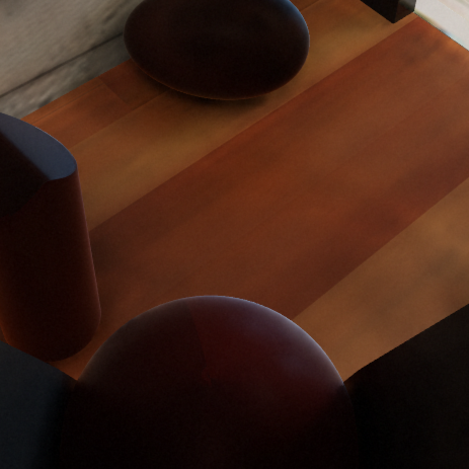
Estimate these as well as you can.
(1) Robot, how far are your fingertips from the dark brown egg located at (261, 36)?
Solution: Looks like 17.1 cm.
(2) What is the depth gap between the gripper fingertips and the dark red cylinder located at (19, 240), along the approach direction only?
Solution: About 7.7 cm along the axis.
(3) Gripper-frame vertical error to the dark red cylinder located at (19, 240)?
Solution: It's 1.6 cm down in the gripper's frame.
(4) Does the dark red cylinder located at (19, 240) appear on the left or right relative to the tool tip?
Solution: My answer: left.
